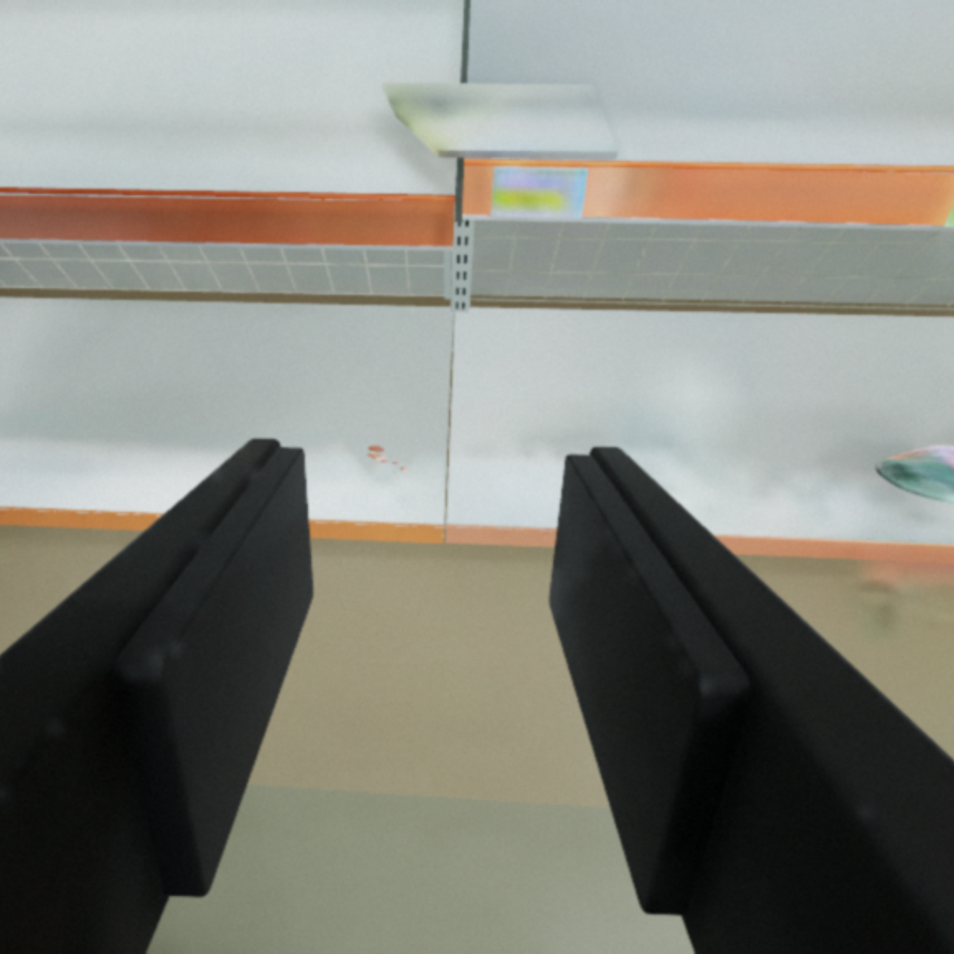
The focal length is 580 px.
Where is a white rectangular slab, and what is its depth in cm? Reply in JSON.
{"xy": [487, 133], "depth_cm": 34.1}
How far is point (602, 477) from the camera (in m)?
0.064
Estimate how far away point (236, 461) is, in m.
0.065
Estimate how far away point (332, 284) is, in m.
0.914
